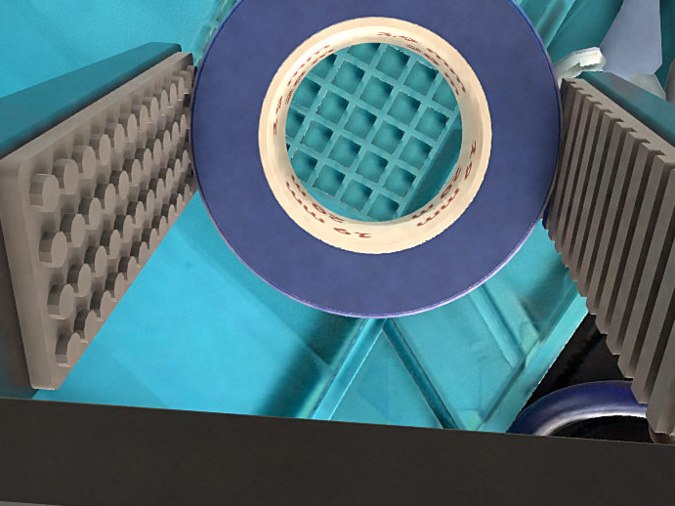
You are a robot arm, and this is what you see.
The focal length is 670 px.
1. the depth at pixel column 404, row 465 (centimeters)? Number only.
2.4
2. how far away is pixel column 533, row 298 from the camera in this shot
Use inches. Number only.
6.9
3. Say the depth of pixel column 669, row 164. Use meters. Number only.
0.062
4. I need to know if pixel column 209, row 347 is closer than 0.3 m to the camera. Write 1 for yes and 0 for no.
1
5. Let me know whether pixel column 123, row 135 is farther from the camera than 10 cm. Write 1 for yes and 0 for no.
0
